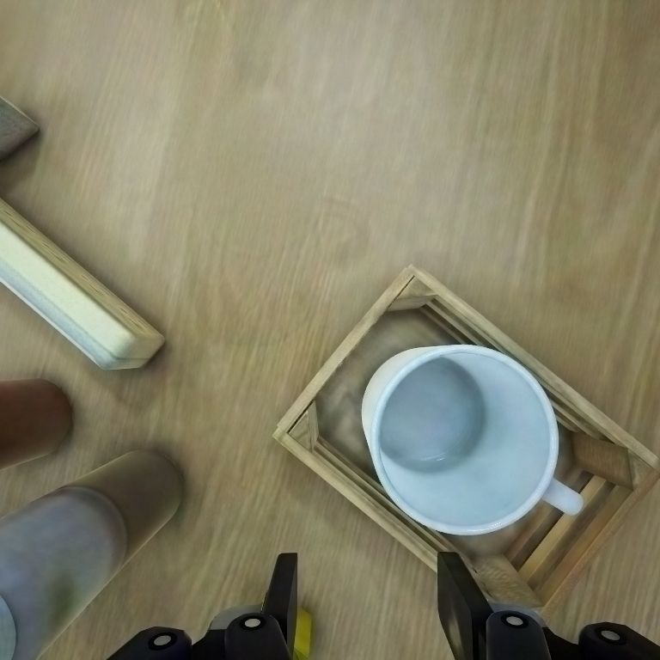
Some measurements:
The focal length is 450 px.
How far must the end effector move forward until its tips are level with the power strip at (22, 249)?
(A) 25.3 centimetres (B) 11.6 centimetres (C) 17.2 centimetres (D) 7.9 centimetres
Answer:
D
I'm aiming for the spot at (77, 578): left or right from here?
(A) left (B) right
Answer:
A
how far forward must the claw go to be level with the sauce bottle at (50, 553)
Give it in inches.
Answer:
0.3 inches.
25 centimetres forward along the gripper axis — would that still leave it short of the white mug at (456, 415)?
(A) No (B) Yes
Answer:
A
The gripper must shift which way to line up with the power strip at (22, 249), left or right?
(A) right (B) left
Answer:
B
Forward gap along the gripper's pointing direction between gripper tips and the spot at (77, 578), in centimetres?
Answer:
1.6 centimetres.
